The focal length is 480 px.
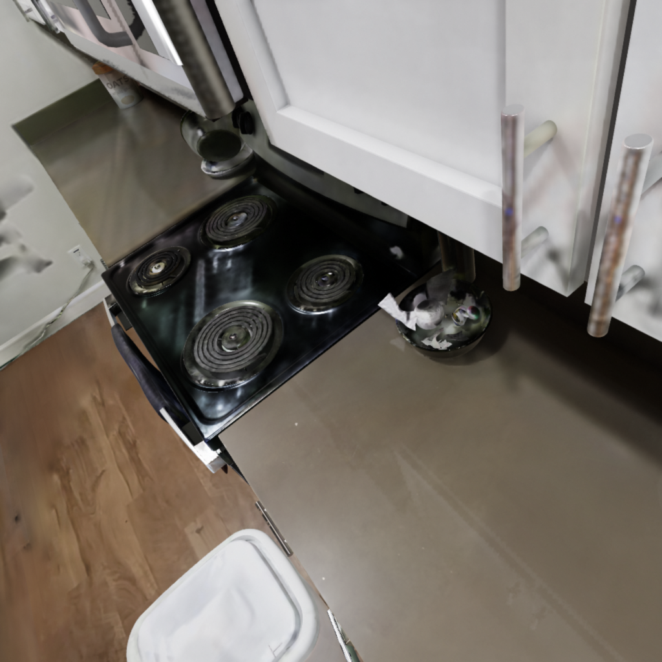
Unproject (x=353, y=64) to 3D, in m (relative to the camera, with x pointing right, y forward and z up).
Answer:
(0.020, 0.409, 0.227)

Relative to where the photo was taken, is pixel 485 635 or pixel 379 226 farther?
pixel 379 226

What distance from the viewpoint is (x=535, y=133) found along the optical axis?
26.4cm

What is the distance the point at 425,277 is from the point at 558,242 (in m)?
0.709

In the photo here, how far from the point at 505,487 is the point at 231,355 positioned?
595mm

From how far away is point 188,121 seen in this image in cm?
145.6

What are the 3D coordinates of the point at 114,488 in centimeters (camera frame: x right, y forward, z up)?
(-91.8, 202.3, -66.6)

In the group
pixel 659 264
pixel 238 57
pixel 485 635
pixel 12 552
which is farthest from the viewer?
pixel 12 552

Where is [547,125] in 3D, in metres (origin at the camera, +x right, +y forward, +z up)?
(0.121, 0.266, 0.114)

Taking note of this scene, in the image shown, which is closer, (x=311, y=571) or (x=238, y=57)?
(x=238, y=57)

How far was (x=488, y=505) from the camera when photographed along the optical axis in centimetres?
69.8

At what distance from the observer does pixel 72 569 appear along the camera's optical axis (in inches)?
72.29

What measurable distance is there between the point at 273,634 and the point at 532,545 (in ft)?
1.923

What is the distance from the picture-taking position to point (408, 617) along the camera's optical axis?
636 millimetres

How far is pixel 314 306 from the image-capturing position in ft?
3.622

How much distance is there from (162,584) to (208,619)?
2.714ft

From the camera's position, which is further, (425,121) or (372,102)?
(372,102)

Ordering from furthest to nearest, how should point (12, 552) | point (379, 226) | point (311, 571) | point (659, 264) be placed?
point (12, 552) > point (379, 226) > point (311, 571) > point (659, 264)

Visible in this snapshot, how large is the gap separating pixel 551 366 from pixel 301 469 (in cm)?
45.9

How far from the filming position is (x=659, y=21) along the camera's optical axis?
19.9cm

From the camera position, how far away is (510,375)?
2.696ft

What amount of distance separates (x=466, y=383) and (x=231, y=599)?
68.4 centimetres

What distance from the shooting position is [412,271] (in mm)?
1039
